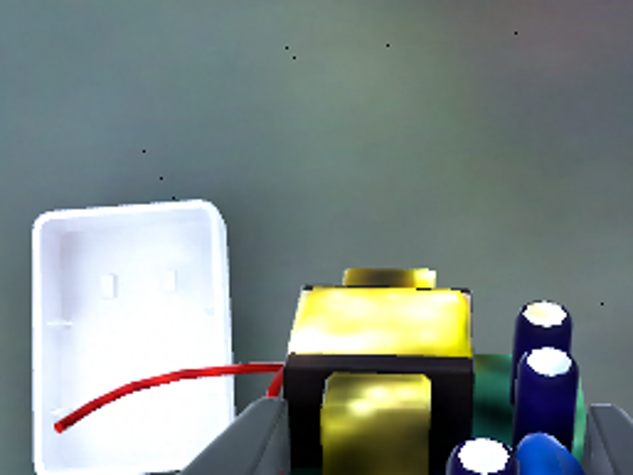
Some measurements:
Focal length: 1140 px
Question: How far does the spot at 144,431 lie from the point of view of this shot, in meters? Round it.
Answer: Its depth is about 0.25 m.

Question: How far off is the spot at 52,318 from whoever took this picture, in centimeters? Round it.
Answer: Close to 25 cm.

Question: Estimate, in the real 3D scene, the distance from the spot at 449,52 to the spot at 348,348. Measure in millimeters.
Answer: About 201 mm, straight-line.

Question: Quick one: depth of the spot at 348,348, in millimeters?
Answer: The camera is 114 mm from the spot at 348,348.

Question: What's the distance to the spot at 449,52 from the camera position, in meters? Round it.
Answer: 0.30 m or so.

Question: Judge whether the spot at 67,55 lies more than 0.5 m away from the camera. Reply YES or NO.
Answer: NO

